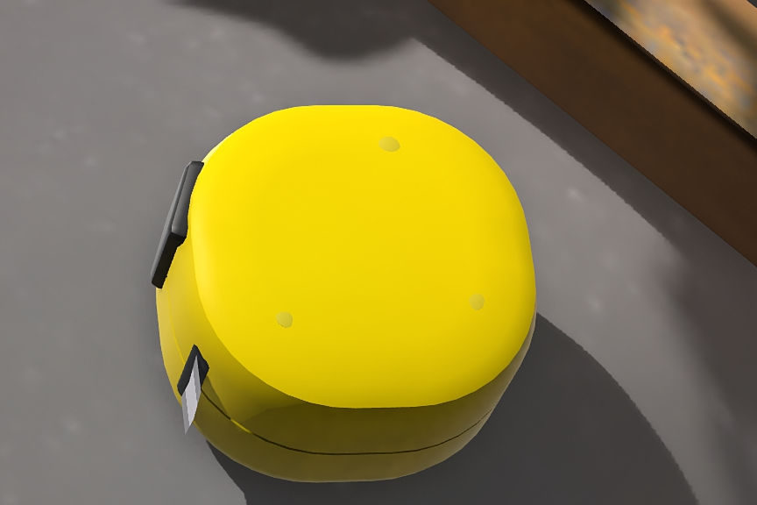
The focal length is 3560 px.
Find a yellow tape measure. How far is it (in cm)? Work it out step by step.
Location: (305, 309)
Endpoints: (155, 293), (535, 293)
Apparent size = 535 - 155 = 380 px
True size ≈ 6.5 cm
Depth = focal length * true size / apparent size = 3560 * 6.5 / 380 = 60.9 cm
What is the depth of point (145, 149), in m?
0.66
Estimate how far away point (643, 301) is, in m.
0.66
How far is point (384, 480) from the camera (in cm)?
63.1
